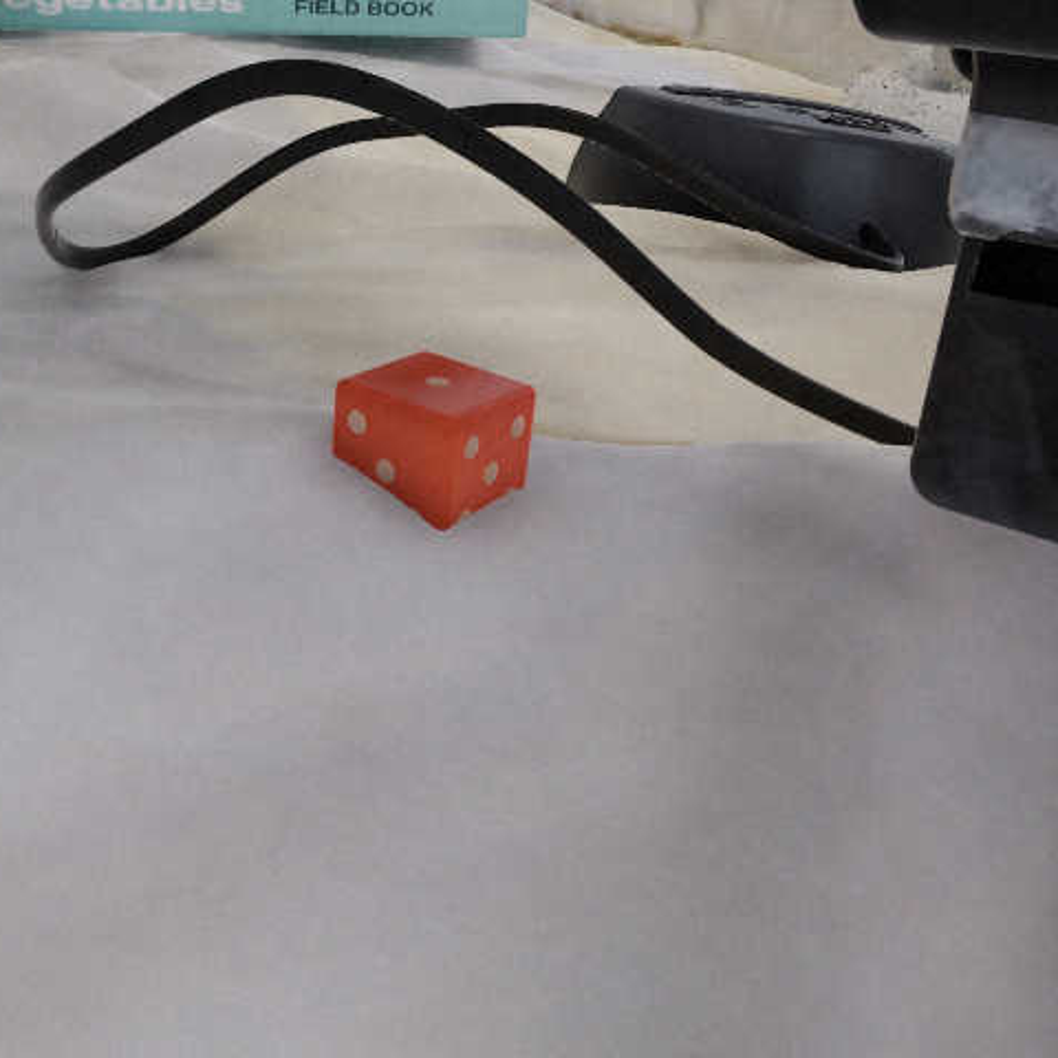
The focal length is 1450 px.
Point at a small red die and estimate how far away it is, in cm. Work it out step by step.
Pixel: (472, 448)
Endpoints: (335, 408), (526, 470)
Span in the image = sqrt((526 - 335)^2 + (470 - 408)^2) = 201 px
Real span ≈ 2.2 cm
Depth = focal length * real span / span in the image = 1450 * 2.2 / 201 = 15.9 cm
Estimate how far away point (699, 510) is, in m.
0.165
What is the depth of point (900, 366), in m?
0.270
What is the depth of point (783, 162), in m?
0.329
